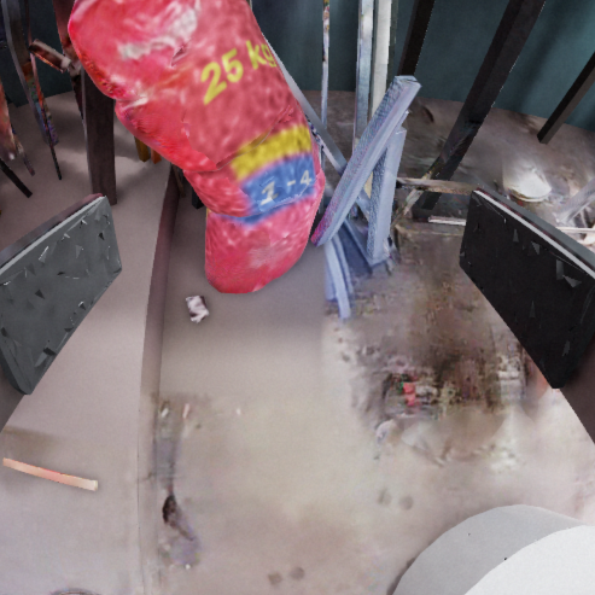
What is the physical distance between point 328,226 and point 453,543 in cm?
69.1

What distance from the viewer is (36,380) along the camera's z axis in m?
0.06

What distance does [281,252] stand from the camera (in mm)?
714

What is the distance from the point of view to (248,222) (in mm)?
627

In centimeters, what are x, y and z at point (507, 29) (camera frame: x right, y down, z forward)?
(30.6, -38.7, 37.4)

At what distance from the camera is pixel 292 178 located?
560 millimetres

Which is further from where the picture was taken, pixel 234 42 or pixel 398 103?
pixel 398 103

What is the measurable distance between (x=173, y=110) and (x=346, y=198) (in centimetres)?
37.0

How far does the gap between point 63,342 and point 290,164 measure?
52.0cm

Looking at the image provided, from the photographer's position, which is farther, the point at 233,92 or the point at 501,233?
the point at 233,92

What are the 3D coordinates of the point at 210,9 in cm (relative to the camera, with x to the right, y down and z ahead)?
(-10.1, -33.7, 33.1)

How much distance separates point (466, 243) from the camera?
91 mm

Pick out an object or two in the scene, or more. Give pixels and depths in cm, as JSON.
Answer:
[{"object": "blue grey profile", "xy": [398, 97], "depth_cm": 45.1}, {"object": "red sack", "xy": [272, 180], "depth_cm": 53.7}, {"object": "long dark bar", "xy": [503, 54], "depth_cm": 41.4}]

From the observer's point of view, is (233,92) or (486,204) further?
(233,92)

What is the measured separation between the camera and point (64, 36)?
0.54 m

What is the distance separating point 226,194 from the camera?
0.54 m

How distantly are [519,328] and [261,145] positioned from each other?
494 millimetres

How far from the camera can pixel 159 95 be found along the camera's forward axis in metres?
0.38
